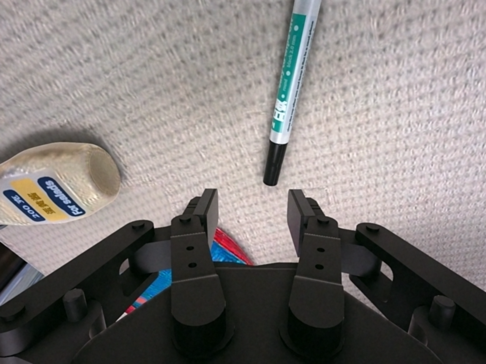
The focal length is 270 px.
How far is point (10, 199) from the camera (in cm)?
23.0
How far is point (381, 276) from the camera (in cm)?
11.2
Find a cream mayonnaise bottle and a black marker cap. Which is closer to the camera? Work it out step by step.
Cream mayonnaise bottle: at (67, 178), depth ≈ 21.8 cm
Black marker cap: at (271, 166), depth ≈ 24.0 cm
Depths: 21.8 < 24.0
Closer: cream mayonnaise bottle
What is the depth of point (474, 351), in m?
0.067
